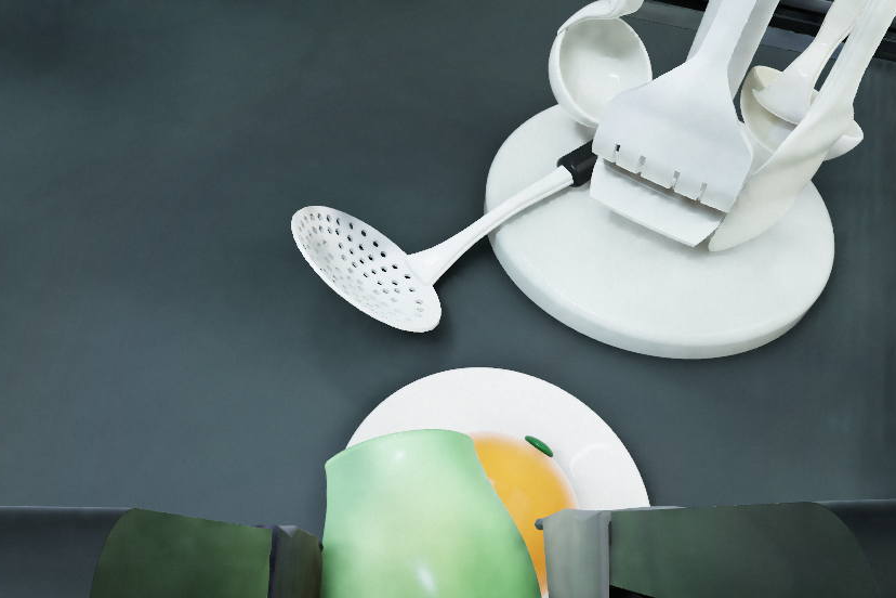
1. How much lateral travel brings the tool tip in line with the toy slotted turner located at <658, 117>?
The side offset from the fingertips to the toy slotted turner located at <658, 117> works out to 2.9 inches to the right.
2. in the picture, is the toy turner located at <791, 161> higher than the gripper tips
Yes.
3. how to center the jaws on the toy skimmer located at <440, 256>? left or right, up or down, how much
To aim the arm at the toy skimmer, jog it 0.4 inches to the right and 1.6 inches up.
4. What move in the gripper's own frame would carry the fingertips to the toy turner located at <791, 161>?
The fingertips will meet the toy turner located at <791, 161> after a gripper-frame move of 4.7 inches to the right, 2.8 inches up and 5.2 inches forward.
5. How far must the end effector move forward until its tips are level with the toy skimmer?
The forward distance from the fingertips along the gripper's axis to the toy skimmer is 7.0 inches.
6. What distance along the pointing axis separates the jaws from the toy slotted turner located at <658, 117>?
The approach depth from the fingertips to the toy slotted turner located at <658, 117> is about 4.7 inches.
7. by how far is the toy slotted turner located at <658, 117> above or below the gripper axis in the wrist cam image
To line the gripper up with the toy slotted turner located at <658, 117> in its own frame, it must move 3.3 inches up.
